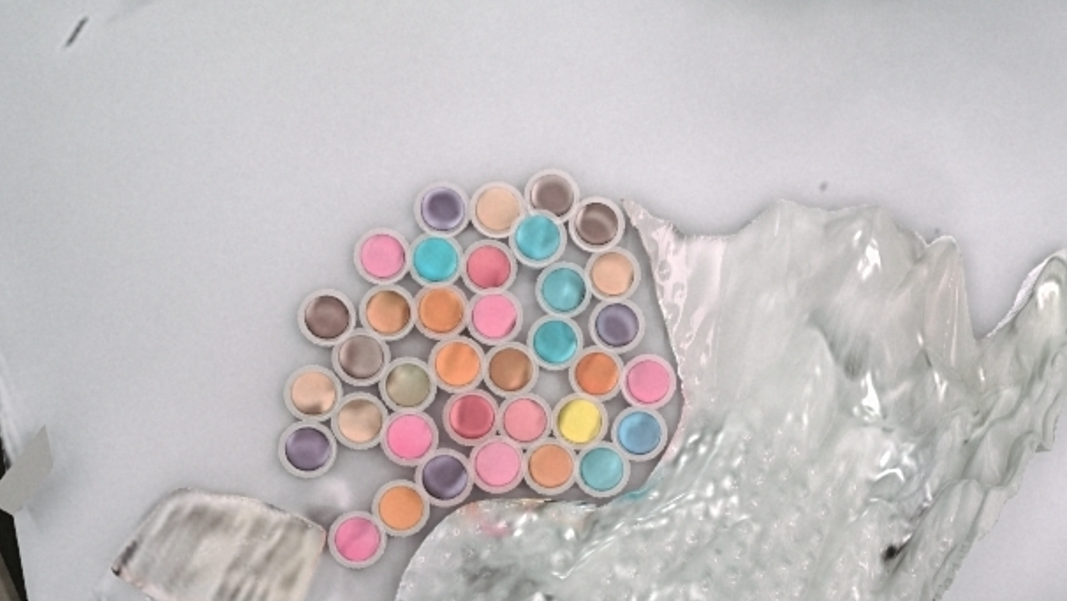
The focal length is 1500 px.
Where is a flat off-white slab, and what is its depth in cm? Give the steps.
Position in the image: (254, 573)
Opposite edges: (135, 535), (311, 576)
Apparent span = √((311 - 135)² + (576 - 535)²) = 181 px
Real span ≈ 7.8 cm
Depth = focal length · real span / apparent span = 1500 · 7.8 / 181 = 64.6 cm
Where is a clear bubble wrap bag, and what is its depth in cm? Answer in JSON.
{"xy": [846, 415], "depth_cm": 66.8}
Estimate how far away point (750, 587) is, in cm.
63.4
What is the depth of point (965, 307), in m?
0.691
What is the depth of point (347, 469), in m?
0.674
